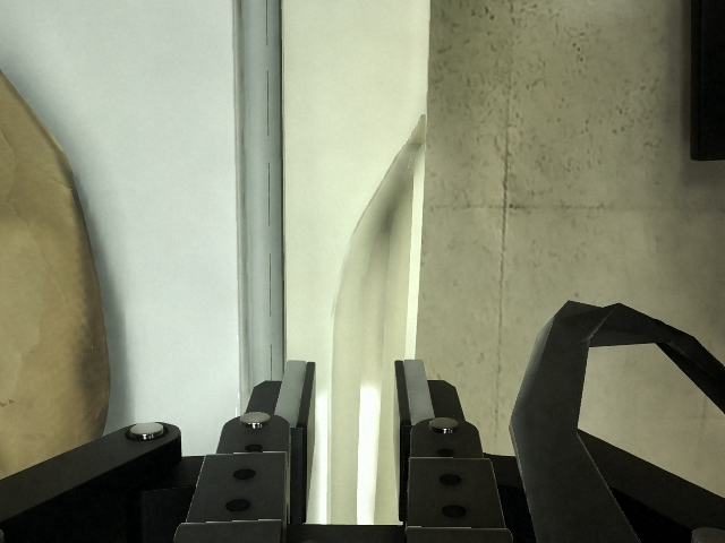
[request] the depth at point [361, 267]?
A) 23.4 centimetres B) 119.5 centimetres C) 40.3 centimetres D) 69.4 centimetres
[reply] A)
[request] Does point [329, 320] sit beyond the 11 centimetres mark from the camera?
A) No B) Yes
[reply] B)
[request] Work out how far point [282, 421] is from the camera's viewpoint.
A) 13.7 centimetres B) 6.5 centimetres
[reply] A)
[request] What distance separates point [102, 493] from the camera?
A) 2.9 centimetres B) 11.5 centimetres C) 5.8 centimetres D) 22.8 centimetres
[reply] B)
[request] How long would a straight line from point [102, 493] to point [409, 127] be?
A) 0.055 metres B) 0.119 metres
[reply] B)
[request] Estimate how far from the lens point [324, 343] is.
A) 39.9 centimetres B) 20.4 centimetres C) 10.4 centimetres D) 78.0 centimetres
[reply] B)
